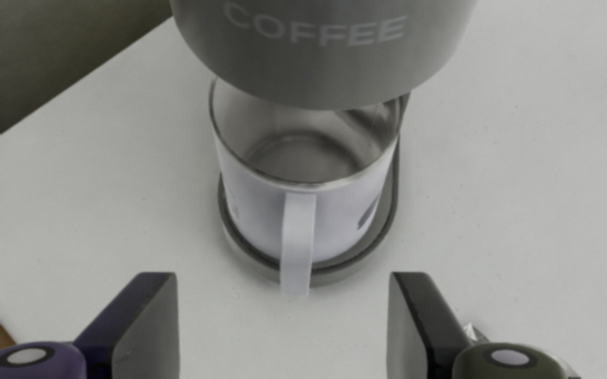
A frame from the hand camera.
From the viewpoint of this shot, is the surface at (605, 179) under 30 cm away? -> no
What's the depth to the surface at (505, 162), in cm? Reply in plain English. -> Approximately 41.2 cm.
Compute the depth of the surface at (400, 370) in camera coordinates. Report lengths in cm. Reply in plain English. -> It's 9.6 cm away.
